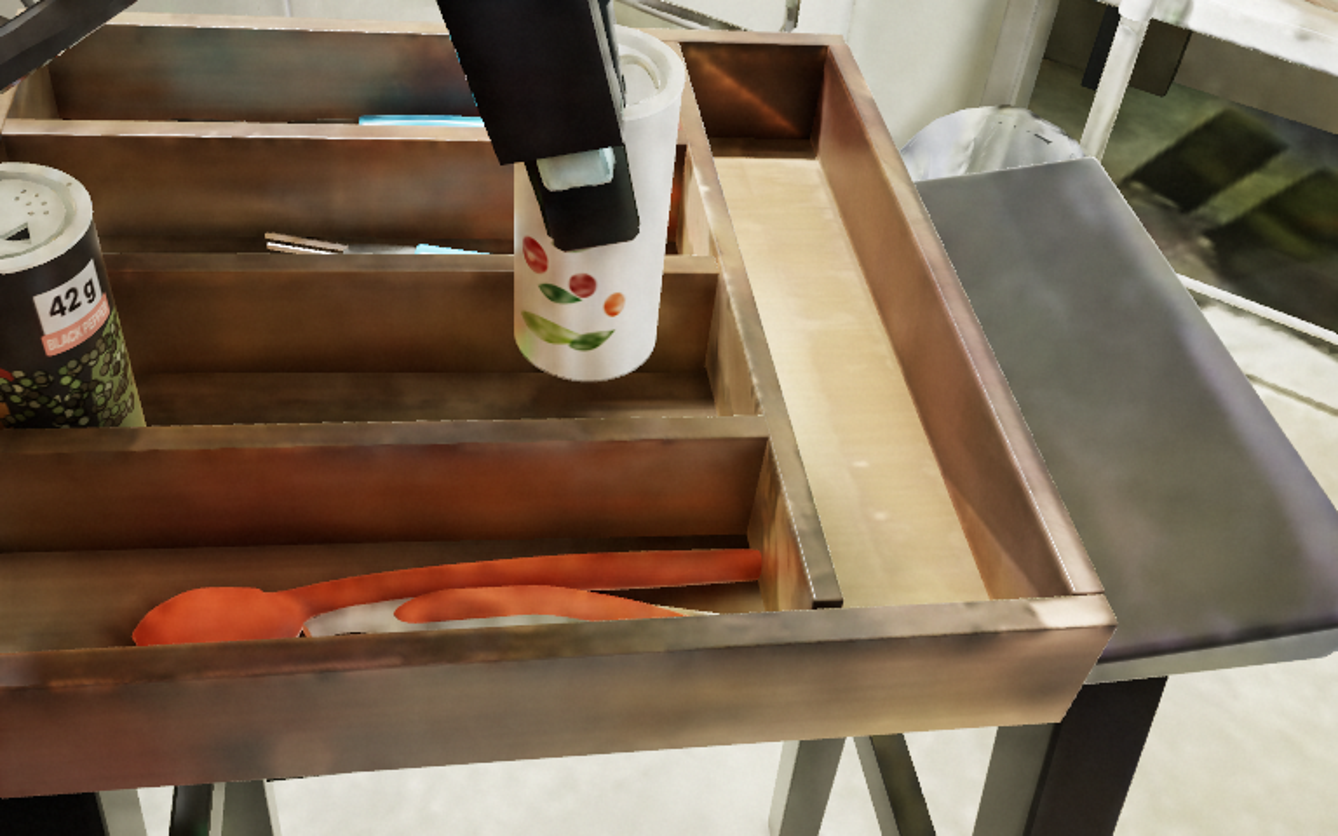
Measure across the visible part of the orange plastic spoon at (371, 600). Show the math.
Real span ≈ 16.6 cm
Opposite edges: (139, 623), (760, 563)
Span in pixels = √((760 - 139)² + (623 - 563)²) = 624 px
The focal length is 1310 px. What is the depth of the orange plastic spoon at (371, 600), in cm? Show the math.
Distance from the camera = focal length × real span / span in pixels = 1310 × 16.6 / 624 = 34.8 cm
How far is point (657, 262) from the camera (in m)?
0.351
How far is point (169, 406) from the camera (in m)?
0.400
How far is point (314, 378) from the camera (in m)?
0.416
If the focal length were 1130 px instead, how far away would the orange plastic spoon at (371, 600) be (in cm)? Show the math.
Distance from the camera = focal length × real span / span in pixels = 1130 × 16.6 / 624 = 30.1 cm
